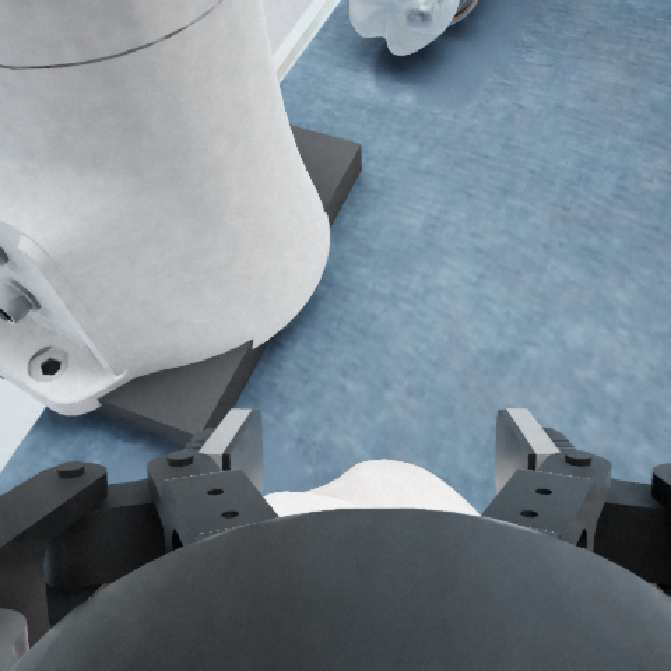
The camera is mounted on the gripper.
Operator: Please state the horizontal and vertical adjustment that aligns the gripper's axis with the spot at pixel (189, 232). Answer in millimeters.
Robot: 67 mm to the left, 50 mm up.
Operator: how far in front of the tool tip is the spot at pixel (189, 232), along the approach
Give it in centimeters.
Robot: 8.9 cm.
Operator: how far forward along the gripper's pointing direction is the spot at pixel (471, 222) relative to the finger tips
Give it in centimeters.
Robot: 20.1 cm.
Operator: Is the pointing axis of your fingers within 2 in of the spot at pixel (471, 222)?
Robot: No.
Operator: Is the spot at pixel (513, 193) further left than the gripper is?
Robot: No.
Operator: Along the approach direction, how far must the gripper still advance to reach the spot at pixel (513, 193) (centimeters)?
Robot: 21.4 cm.
